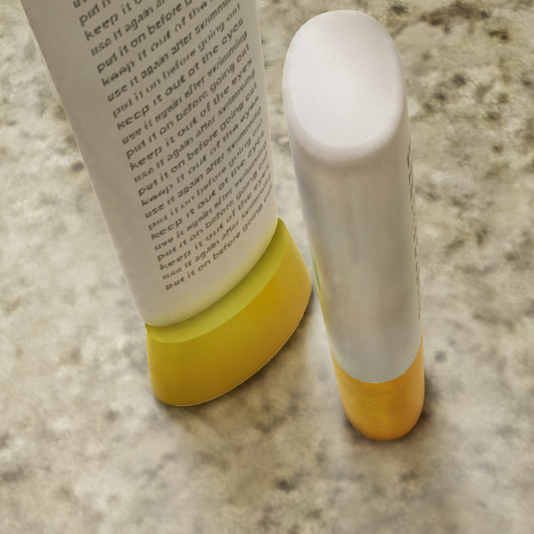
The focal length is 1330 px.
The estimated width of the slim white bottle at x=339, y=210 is 0.023 m.
